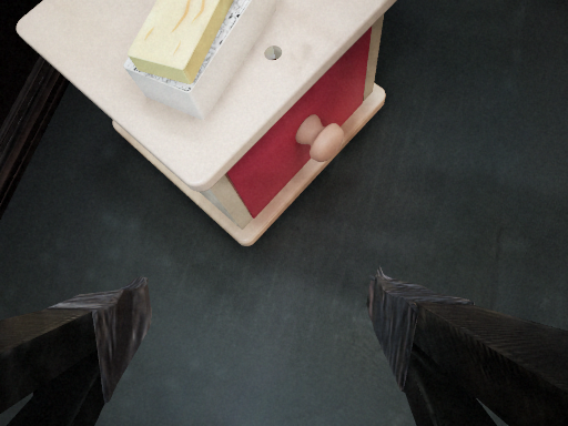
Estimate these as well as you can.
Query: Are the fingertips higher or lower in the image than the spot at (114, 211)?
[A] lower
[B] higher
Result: [A]
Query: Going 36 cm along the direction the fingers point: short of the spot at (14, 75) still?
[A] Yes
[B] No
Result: [B]
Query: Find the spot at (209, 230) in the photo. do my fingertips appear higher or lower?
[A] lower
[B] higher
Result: [A]
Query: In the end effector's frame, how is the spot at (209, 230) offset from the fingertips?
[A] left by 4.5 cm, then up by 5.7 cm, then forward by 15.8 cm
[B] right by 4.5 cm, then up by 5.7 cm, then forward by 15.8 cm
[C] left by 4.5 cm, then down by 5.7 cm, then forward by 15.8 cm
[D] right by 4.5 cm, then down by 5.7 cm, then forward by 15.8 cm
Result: [C]
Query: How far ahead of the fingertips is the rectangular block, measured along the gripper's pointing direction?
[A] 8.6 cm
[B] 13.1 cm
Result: [A]
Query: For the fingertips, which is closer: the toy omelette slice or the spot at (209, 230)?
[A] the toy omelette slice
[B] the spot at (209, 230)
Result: [A]
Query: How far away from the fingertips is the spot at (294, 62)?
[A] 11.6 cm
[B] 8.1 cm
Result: [A]
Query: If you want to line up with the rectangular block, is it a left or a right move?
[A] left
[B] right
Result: [A]
